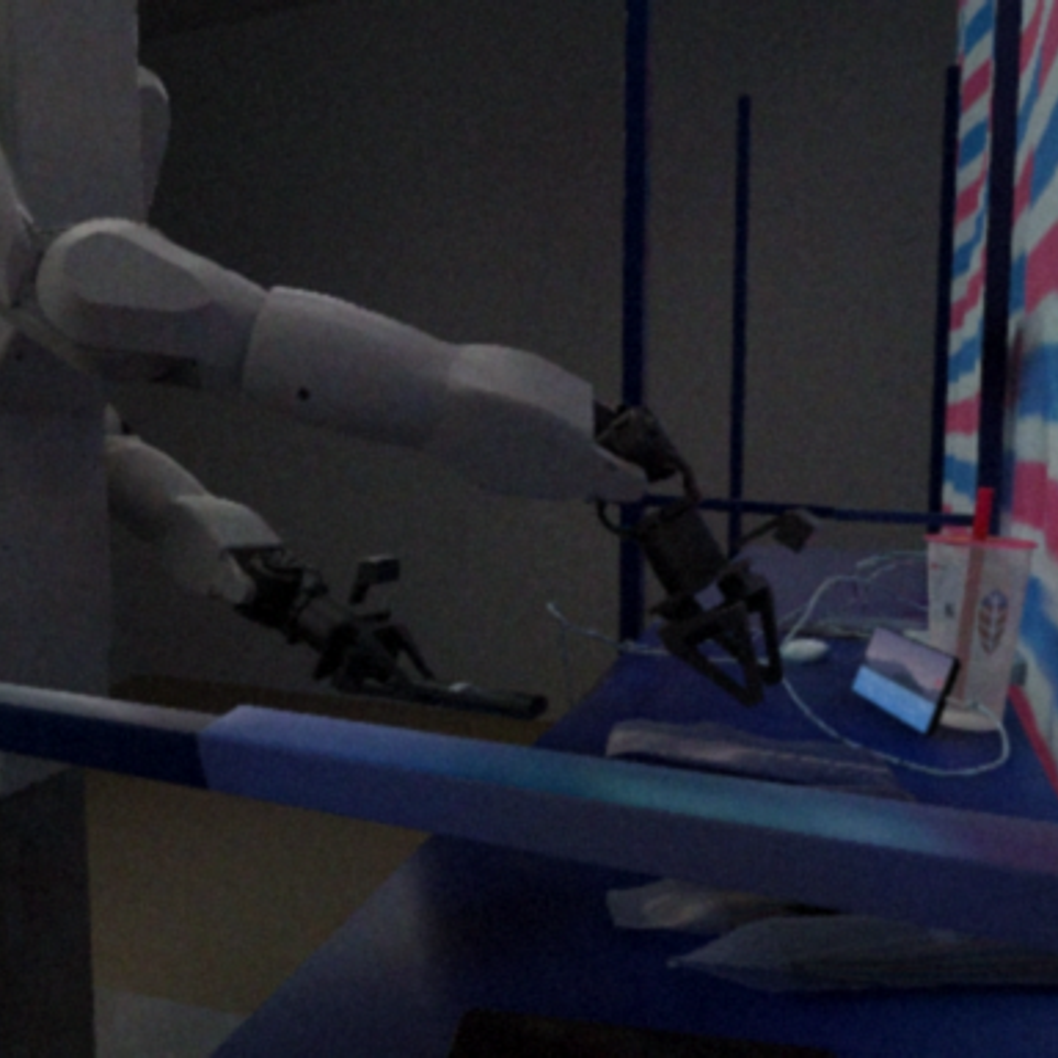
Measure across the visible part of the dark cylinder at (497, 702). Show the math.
Actual size: about 11.5 cm
Endpoints: (432, 692), (547, 710)
Apparent size = sqrt((547 - 432)^2 + (710 - 692)^2) = 116 px
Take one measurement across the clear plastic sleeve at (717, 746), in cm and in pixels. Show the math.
Actual size: about 22.1 cm
Endpoints: (611, 732), (892, 770)
Apparent size = sqrt((892 - 611)^2 + (770 - 732)^2) = 284 px
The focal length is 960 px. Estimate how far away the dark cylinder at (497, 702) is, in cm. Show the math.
Depth = focal length * actual size / apparent size = 960 * 11.5 / 116 = 95.2 cm
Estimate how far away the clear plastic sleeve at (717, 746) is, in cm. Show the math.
Depth = focal length * actual size / apparent size = 960 * 22.1 / 284 = 74.7 cm
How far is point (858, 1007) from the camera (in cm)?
44.6
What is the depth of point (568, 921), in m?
0.53
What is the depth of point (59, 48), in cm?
91.5
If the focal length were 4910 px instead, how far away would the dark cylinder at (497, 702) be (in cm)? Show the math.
Depth = focal length * actual size / apparent size = 4910 * 11.5 / 116 = 486.8 cm
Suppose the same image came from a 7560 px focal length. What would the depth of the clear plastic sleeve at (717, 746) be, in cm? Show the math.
Depth = focal length * actual size / apparent size = 7560 * 22.1 / 284 = 588.3 cm
